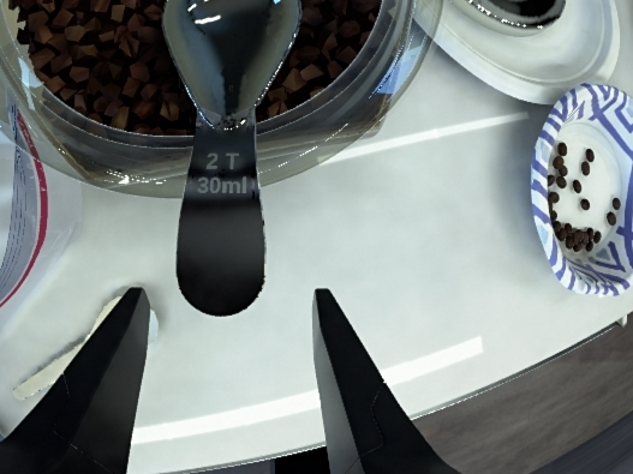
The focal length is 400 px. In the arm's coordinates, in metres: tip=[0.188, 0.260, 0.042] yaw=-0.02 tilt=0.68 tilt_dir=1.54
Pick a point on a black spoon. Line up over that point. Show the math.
Black spoon: pixel (260, 18)
Spot straight below the gripper: (229, 296)
Gap right in the image ~ 0.009 m
Gap up in the image ~ 0.096 m
Image right, in the arm's axes = (cos(yaw), sin(yaw)) = (cos(-0.02), sin(-0.02)) = (1.000, -0.020)
Image up, in the arm's axes = (-sin(yaw), cos(yaw)) = (0.020, 1.000)
Move = gap right * image right + gap up * image up = 0.009 * (1.000, -0.020) + 0.096 * (0.020, 1.000) = (0.011, 0.096) m
Target = tip + move = (0.188, 0.260) + (0.011, 0.096) = (0.199, 0.356) m
Distance to move = sqrt(0.011**2 + 0.096**2) = 0.097 m
Already lined up (within 0.02 m)? 0.097 >= 0.02, so no
